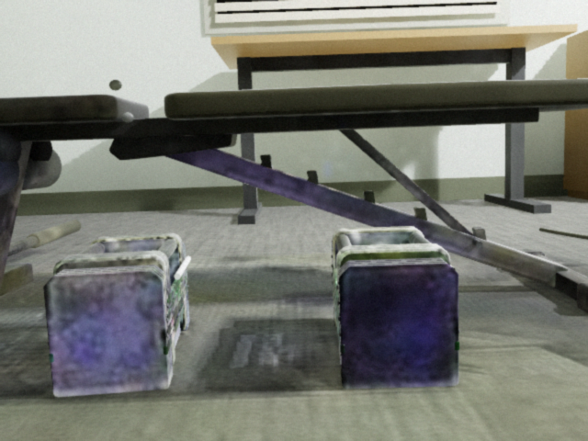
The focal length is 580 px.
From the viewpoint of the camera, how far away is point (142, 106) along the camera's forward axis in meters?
1.206

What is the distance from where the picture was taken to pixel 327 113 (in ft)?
3.372

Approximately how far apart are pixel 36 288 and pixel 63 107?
498 mm

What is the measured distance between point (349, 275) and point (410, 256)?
88 millimetres

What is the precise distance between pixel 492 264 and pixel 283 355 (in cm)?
51.2

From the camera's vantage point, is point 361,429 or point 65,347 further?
point 65,347

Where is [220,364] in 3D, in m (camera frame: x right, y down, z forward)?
(-0.102, 0.201, 0.808)

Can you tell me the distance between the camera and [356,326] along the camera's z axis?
2.289 ft

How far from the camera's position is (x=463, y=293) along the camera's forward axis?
1.142 m

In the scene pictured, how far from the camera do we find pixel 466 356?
0.806 meters

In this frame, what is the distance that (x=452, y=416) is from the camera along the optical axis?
629 millimetres

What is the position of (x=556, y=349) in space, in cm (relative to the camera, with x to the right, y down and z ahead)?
(37.1, 18.2, 81.8)

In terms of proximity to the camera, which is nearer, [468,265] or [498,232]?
[468,265]

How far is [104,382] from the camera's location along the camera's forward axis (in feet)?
2.353

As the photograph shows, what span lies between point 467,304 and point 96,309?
0.664 metres

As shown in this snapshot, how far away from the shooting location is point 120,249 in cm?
90.5

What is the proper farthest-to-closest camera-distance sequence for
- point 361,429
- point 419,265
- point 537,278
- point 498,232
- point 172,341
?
1. point 498,232
2. point 537,278
3. point 172,341
4. point 419,265
5. point 361,429

